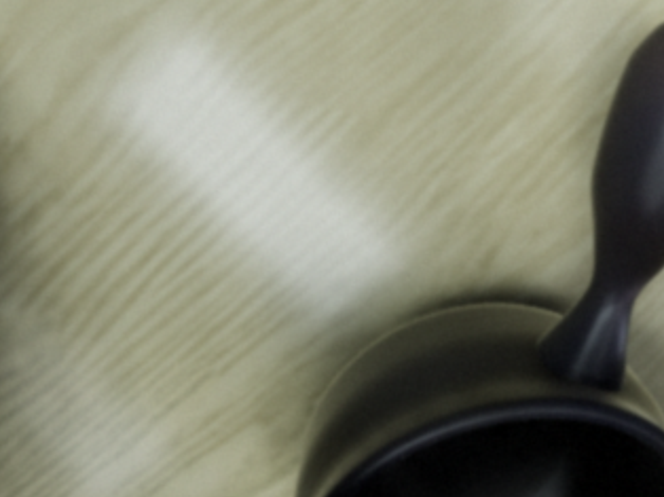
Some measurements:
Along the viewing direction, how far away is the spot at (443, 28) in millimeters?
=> 198
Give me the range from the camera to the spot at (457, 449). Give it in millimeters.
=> 217
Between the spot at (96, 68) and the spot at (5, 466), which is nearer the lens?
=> spot at (96, 68)
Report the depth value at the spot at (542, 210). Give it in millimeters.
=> 206
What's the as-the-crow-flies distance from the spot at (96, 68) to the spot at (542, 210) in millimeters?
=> 152
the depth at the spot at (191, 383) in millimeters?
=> 226
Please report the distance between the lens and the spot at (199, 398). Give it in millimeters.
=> 227
